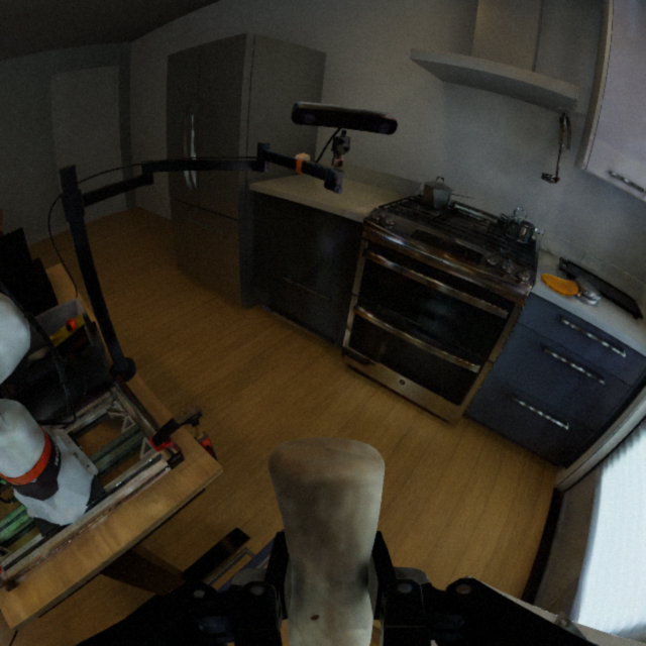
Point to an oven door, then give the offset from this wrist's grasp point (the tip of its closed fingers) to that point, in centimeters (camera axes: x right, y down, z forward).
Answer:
(431, 364), offset (51.0, 9.7, 134.3)

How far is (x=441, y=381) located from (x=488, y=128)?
4.477 feet

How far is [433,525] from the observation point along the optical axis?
1.15 metres

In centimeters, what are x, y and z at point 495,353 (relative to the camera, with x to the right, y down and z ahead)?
(73.0, 13.1, 123.6)

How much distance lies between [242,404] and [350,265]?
2.926 feet

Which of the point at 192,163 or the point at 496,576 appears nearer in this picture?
the point at 192,163

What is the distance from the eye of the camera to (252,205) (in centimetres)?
182.7

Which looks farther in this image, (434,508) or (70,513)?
(434,508)

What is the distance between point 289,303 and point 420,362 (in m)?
0.88

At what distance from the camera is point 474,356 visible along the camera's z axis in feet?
4.27

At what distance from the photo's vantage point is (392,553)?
105.1 cm

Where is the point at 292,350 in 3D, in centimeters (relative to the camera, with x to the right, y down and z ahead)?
(-18.8, 17.0, 196.8)

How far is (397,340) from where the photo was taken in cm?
152.4

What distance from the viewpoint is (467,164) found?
153.1cm

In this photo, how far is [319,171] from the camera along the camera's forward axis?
1.762 feet

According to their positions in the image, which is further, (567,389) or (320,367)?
(320,367)

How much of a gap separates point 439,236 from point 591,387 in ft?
3.14

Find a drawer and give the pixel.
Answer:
(527,357)

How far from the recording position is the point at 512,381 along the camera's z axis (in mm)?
1299
